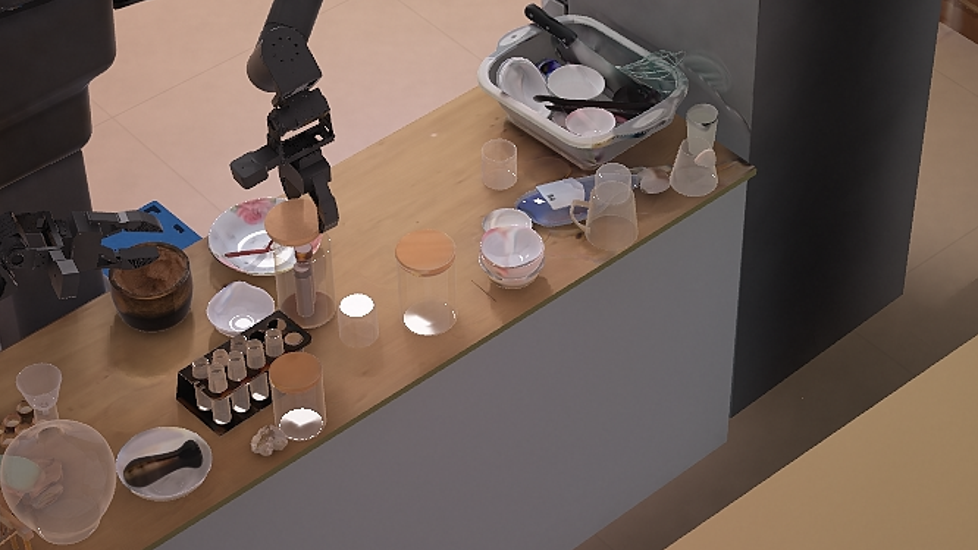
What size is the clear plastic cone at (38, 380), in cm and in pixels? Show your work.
Physical size: about 7.2 cm
Edges: (38, 364), (38, 410)
Size in the image = 410 - 364 = 46 px
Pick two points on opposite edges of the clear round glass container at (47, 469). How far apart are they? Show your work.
Physical size: about 18.0 cm
Edges: (9, 444), (107, 509)
Size in the image = sqrt((107 - 9)^2 + (509 - 444)^2) = 118 px
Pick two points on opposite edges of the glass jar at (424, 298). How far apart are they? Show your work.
Physical size: about 9.8 cm
Edges: (398, 299), (456, 297)
Size in the image = sqrt((456 - 398)^2 + (299 - 297)^2) = 58 px
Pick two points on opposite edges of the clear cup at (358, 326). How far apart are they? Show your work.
Physical size: about 9.1 cm
Edges: (358, 293), (358, 347)
Size in the image = 347 - 293 = 54 px
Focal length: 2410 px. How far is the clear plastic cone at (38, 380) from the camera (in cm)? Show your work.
Depth = focal length * physical size / size in the image = 2410 * 7.2 / 46 = 377.2 cm
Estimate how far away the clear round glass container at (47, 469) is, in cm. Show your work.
Depth = focal length * physical size / size in the image = 2410 * 18.0 / 118 = 367.6 cm
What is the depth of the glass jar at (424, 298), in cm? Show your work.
Depth = focal length * physical size / size in the image = 2410 * 9.8 / 58 = 407.2 cm
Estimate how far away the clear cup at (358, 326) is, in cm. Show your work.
Depth = focal length * physical size / size in the image = 2410 * 9.1 / 54 = 406.1 cm
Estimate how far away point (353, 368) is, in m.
4.05
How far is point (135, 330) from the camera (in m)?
4.12
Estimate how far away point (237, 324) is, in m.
4.12
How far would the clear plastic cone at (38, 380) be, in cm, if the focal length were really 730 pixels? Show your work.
Depth = focal length * physical size / size in the image = 730 * 7.2 / 46 = 114.3 cm
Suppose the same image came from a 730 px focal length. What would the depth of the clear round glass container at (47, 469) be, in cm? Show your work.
Depth = focal length * physical size / size in the image = 730 * 18.0 / 118 = 111.4 cm
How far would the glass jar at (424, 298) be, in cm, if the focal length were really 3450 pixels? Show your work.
Depth = focal length * physical size / size in the image = 3450 * 9.8 / 58 = 582.9 cm
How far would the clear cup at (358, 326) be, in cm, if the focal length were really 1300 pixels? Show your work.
Depth = focal length * physical size / size in the image = 1300 * 9.1 / 54 = 219.1 cm
